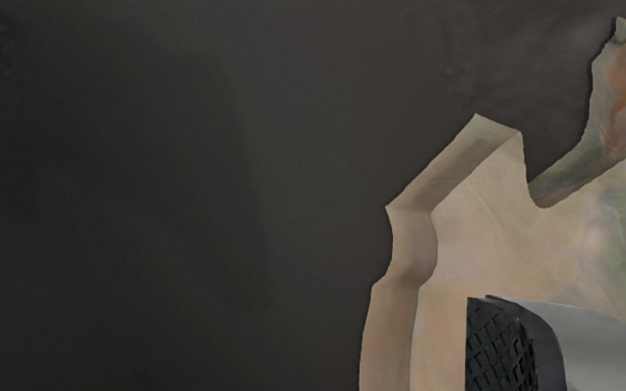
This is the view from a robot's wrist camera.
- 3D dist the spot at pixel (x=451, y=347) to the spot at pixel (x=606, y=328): 3.7 in
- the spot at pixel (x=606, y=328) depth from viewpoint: 2.5 in
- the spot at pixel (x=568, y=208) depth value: 6.5 in
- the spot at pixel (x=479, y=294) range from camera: 6.2 in
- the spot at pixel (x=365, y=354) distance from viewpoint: 6.3 in
